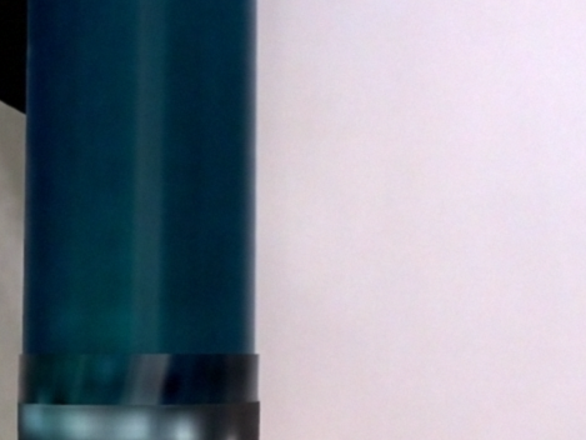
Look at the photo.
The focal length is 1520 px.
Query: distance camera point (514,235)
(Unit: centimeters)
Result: 19.1 cm or so.
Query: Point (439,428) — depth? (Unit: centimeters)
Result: Looks like 19.0 cm.
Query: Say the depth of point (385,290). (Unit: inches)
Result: About 7.6 in from the camera.
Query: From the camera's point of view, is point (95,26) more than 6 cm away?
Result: Yep
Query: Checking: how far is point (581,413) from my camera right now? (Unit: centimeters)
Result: Depth: 18.9 cm.
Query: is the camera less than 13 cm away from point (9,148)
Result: Nope
